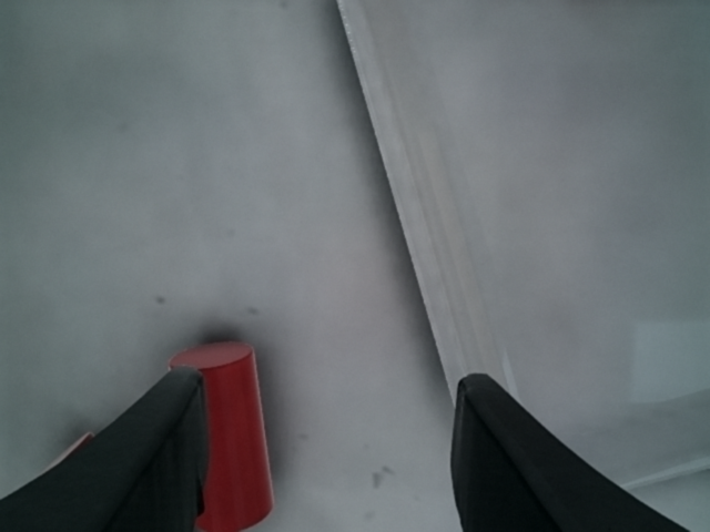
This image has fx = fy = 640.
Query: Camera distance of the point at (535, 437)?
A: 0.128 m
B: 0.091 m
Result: B: 0.091 m
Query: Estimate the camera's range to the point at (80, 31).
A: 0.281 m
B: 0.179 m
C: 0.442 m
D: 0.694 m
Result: B: 0.179 m
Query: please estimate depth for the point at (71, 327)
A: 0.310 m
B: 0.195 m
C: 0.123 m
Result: B: 0.195 m
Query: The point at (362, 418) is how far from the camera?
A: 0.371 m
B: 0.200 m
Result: B: 0.200 m
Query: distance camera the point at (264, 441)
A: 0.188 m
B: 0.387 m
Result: A: 0.188 m
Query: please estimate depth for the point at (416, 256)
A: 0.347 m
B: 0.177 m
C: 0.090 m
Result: B: 0.177 m
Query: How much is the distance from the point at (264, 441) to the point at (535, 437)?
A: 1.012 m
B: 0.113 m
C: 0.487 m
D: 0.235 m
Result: B: 0.113 m
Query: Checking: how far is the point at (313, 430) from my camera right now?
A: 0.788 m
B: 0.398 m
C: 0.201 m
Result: C: 0.201 m
